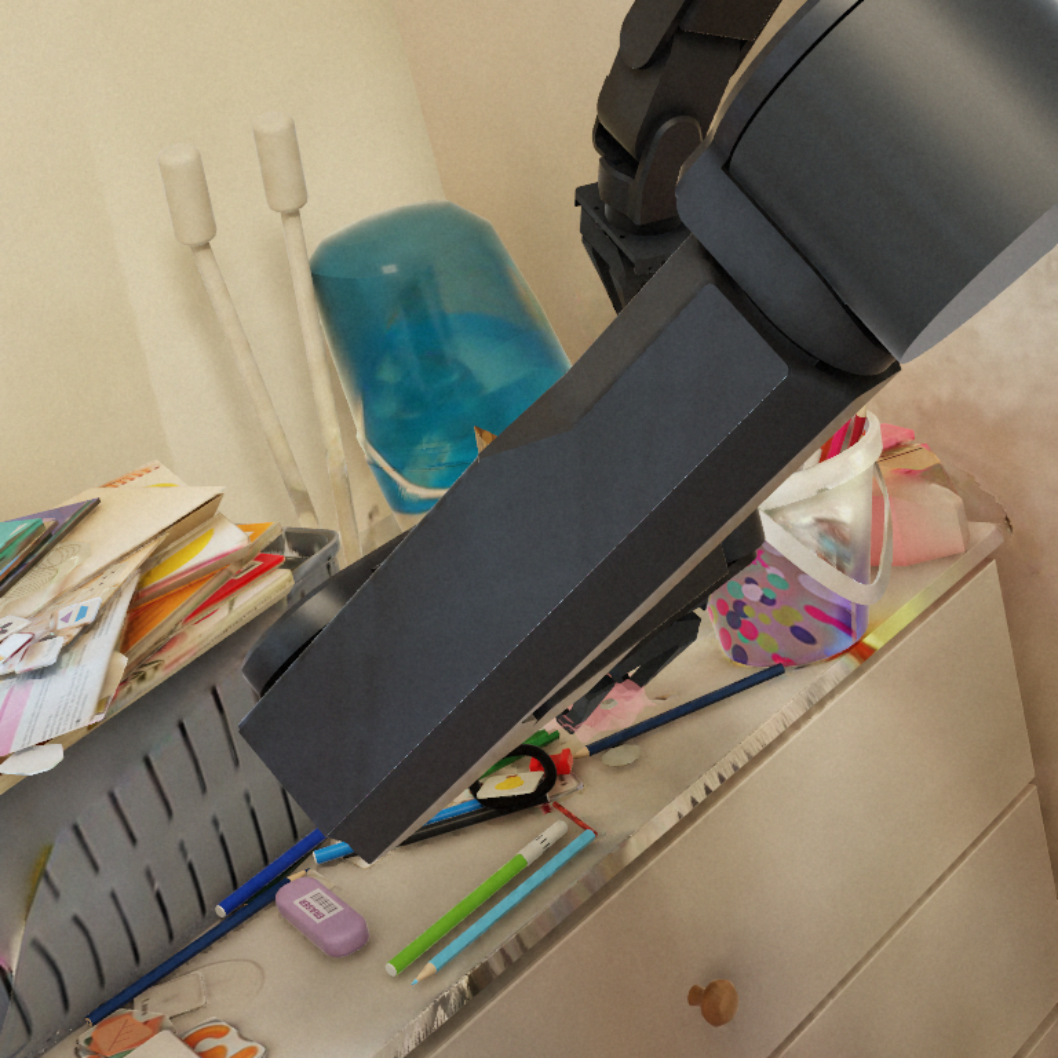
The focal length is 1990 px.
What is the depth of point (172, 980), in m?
1.176
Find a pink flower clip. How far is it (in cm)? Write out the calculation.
Location: (619, 711)
Edges: (575, 735), (644, 690)
Size in the image = sqrt((644 - 575)^2 + (735 - 690)^2) = 82 px
Real size: about 5.3 cm
Distance from the camera = focal length * real size / size in the image = 1990 * 5.3 / 82 = 128.6 cm
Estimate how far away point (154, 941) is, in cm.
120.3
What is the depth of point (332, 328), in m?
1.559
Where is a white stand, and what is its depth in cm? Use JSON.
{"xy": [288, 201], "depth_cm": 150.9}
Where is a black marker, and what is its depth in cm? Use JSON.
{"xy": [460, 820], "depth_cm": 125.2}
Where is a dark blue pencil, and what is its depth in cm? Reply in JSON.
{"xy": [631, 733], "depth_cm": 131.3}
